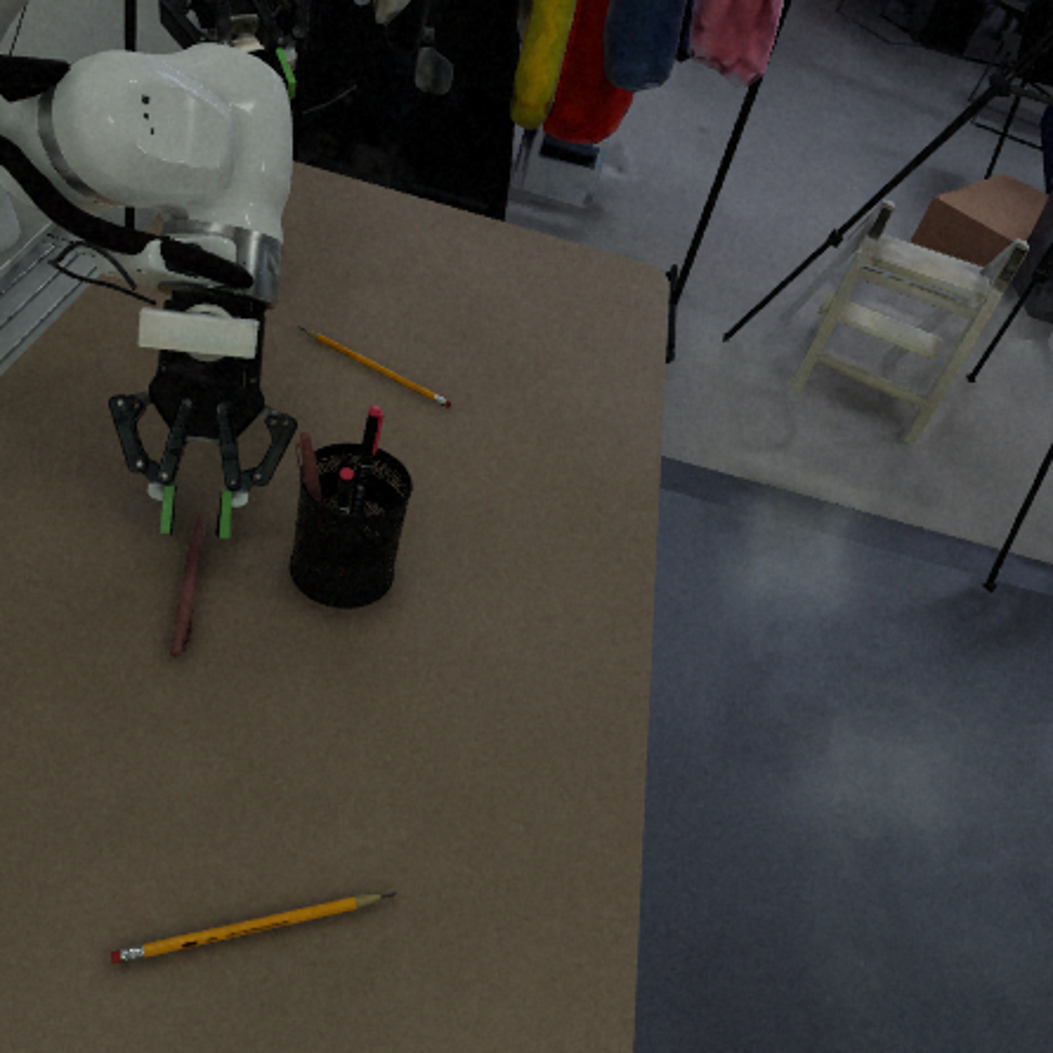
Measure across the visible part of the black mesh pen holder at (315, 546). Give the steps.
Actual size ≈ 7.9 cm
Edge pixels: (297, 515), (401, 537)
Size in pixels = sqrt((401 - 297)^2 + (537 - 515)^2) = 106 px
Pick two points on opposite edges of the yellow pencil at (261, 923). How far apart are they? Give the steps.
Actual size ≈ 16.1 cm
Edge pixels: (111, 958), (396, 893)
Size in pixels = sqrt((396 - 111)^2 + (958 - 893)^2) = 292 px
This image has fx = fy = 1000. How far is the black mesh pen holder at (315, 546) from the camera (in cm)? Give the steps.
Depth = focal length * actual size / size in pixels = 1000 * 7.9 / 106 = 74.5 cm
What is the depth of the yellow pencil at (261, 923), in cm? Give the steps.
Depth = focal length * actual size / size in pixels = 1000 * 16.1 / 292 = 55.1 cm
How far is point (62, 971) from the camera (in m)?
0.543
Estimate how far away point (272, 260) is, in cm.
75.0
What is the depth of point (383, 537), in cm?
73.8
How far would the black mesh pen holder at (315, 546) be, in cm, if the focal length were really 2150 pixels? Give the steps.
Depth = focal length * actual size / size in pixels = 2150 * 7.9 / 106 = 160.2 cm
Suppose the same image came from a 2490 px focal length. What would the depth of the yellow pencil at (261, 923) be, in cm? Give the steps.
Depth = focal length * actual size / size in pixels = 2490 * 16.1 / 292 = 137.3 cm
